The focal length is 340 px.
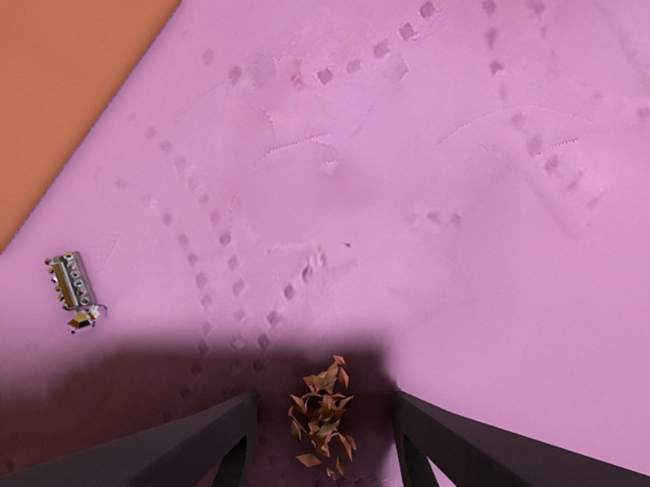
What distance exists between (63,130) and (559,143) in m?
0.147

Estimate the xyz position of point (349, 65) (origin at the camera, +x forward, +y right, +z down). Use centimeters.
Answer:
(10.4, 0.7, -5.4)

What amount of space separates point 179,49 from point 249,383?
0.355ft

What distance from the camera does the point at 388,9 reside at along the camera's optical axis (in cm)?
10.2

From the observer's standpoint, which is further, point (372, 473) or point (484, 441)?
point (372, 473)

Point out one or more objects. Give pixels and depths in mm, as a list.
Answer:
- small crystal earring (71, 288): 107 mm
- rose gold earring (323, 388): 106 mm

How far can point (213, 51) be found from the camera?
10.4cm

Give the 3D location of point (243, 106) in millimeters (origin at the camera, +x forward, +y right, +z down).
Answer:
(105, -25, -42)

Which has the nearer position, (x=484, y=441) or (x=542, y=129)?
(x=484, y=441)

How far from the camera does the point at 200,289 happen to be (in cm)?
11.2

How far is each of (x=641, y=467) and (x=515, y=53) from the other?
5.68 inches

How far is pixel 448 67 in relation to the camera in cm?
10.4

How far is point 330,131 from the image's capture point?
0.106m

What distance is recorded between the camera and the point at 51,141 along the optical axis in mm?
97

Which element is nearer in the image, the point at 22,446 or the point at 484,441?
the point at 484,441

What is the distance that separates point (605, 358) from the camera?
113mm

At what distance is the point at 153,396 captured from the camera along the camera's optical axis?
0.381ft

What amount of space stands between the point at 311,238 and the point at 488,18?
0.085 m
